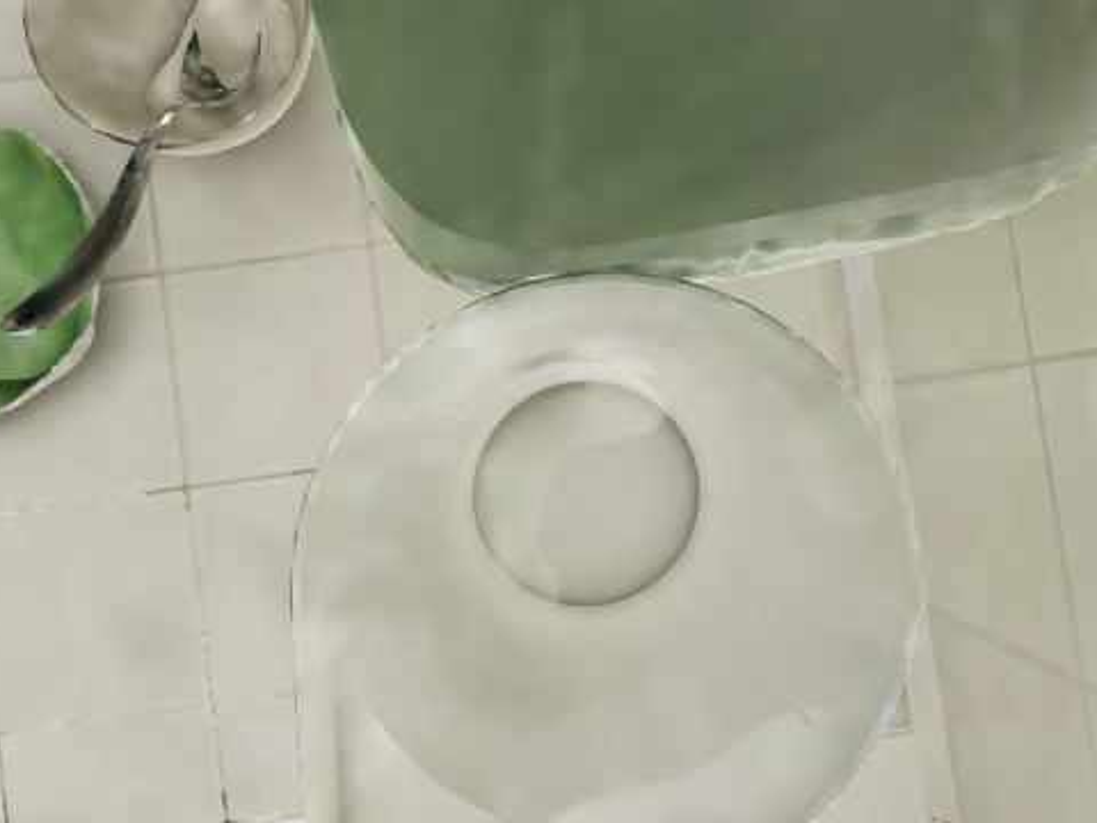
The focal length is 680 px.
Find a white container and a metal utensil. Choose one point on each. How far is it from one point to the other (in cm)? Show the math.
White container: at (629, 620), depth ~ 31.2 cm
Metal utensil: at (211, 92), depth ~ 33.9 cm
Gap in the image plane ~ 32.7 cm
Depth gap = 33.9 - 31.2 = 2.7 cm
Distance = sqrt(gap in the image plane**2 + depth gap**2) = sqrt(32.7**2 + 2.7**2) = 32.8 cm
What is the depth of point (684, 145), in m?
0.128
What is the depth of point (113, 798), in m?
0.348
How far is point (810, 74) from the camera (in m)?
0.124
